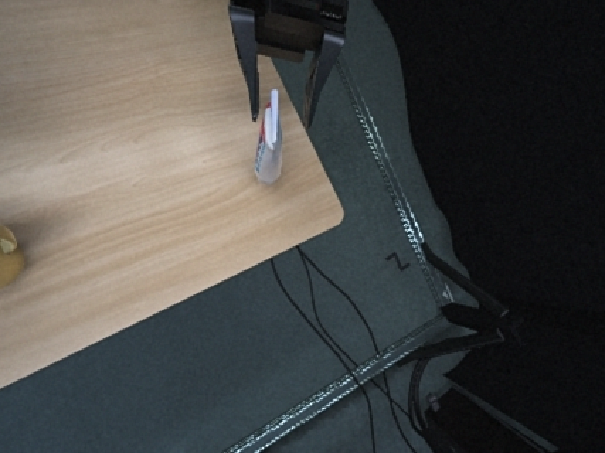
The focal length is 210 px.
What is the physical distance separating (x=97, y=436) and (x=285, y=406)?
0.640 metres

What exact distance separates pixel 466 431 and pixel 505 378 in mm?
258

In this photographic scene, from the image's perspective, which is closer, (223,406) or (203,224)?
(203,224)

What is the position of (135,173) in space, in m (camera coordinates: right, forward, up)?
(-0.237, 0.321, 0.076)

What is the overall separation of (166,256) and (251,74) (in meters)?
0.257

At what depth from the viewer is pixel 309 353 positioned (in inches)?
36.11

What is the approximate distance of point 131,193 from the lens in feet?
1.036

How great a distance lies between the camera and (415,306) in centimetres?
102.4

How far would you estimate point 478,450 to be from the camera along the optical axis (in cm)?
70.3

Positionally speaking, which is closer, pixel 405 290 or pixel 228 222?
pixel 228 222

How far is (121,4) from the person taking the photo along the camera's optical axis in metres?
0.354

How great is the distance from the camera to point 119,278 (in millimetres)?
298

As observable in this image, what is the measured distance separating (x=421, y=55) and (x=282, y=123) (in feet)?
3.719

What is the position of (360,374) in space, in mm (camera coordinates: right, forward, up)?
(251, 898, -627)

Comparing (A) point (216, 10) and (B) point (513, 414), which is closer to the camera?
(A) point (216, 10)

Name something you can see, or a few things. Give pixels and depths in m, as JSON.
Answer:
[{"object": "white toothpaste tube", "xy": [268, 160], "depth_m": 0.251}]

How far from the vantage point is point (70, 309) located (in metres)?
0.283

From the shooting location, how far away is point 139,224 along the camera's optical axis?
0.312m
